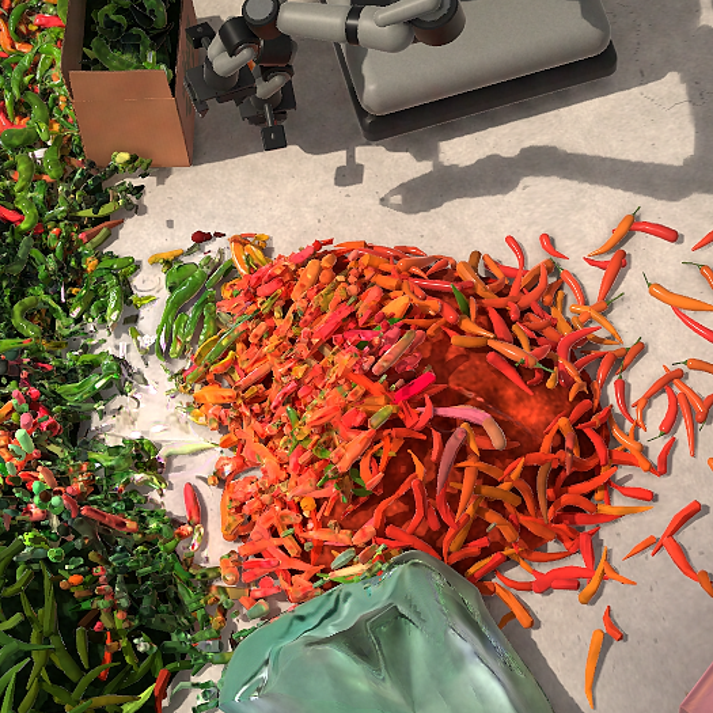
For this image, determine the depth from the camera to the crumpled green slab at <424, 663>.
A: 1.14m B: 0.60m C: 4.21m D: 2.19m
C
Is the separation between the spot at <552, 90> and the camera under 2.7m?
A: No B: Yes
A
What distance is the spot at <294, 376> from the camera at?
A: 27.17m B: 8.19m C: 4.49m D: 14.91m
C
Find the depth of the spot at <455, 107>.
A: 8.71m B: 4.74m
B
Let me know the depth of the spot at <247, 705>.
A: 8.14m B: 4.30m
B
